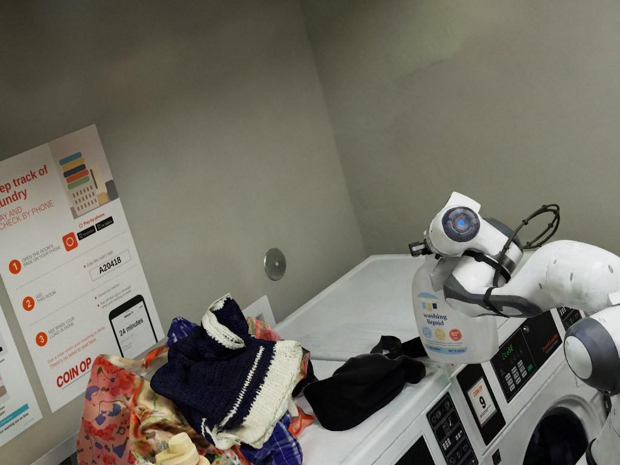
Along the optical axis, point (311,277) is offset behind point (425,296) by 3.4 feet.
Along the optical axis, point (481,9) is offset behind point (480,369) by 1.3 feet.
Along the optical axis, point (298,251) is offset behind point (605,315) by 5.4 feet.
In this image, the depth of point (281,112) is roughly 10.0 feet.
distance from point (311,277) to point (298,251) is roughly 0.3 feet
